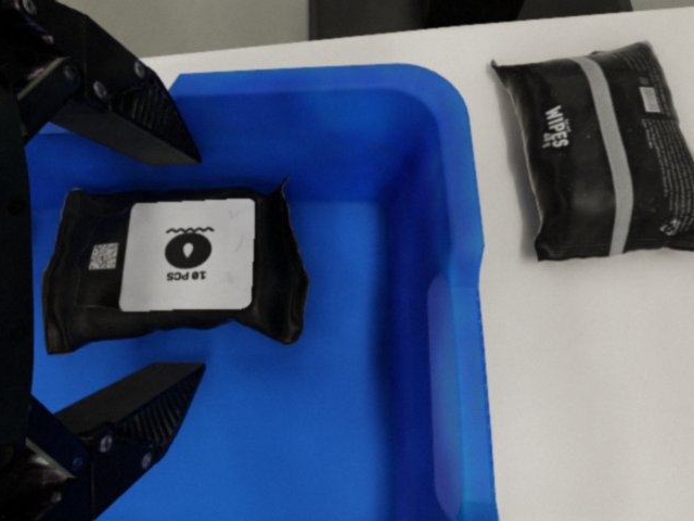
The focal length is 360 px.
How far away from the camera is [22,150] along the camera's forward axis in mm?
68

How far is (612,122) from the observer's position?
181 mm

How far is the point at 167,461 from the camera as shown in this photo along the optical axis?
185 millimetres

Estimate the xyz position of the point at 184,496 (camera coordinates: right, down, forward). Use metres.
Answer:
(-0.082, 0.119, 0.181)

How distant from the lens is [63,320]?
0.175 meters

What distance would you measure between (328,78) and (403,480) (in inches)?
6.74

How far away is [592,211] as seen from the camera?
176 millimetres

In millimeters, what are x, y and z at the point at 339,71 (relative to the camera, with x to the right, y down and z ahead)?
(-3, -73, 141)

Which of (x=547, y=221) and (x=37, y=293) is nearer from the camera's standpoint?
(x=547, y=221)

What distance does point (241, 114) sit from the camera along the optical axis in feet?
0.502

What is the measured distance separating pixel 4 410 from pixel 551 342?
20.8 cm

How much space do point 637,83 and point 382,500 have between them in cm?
24.0

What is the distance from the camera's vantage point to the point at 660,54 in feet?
0.727

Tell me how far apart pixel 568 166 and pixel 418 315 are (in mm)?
107

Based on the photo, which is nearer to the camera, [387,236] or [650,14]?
[387,236]

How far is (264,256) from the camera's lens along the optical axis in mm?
173
